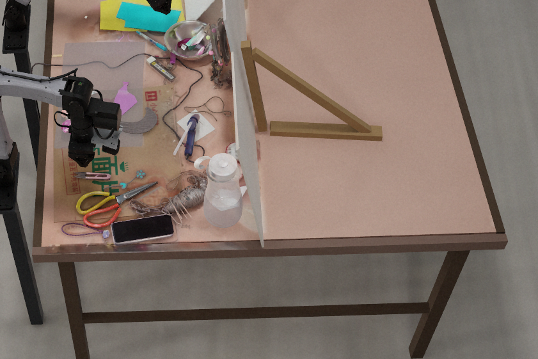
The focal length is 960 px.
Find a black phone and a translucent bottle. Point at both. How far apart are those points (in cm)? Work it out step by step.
Black phone: at (151, 230), depth ≈ 259.9 cm
Translucent bottle: at (219, 167), depth ≈ 244.3 cm
Difference across the image ≈ 24.5 cm
Depth difference = 259.9 - 244.3 = 15.6 cm
Distance = sqrt(difference across the image^2 + depth difference^2) = sqrt(24.5^2 + 15.6^2) = 29.0 cm
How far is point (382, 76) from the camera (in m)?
2.926
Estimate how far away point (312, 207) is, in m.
2.639
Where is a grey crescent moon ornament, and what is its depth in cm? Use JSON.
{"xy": [221, 29], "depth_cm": 281.8}
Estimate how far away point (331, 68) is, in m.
2.956
